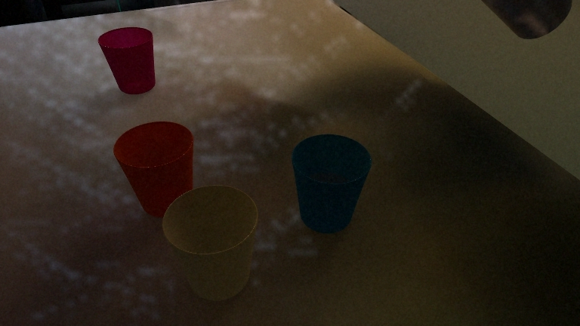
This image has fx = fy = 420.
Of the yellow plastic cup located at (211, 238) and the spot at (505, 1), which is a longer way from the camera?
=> the spot at (505, 1)
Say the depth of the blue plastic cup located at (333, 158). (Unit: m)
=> 0.458 m
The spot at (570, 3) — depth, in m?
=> 0.613 m
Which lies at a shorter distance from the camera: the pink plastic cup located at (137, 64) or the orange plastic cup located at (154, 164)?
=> the orange plastic cup
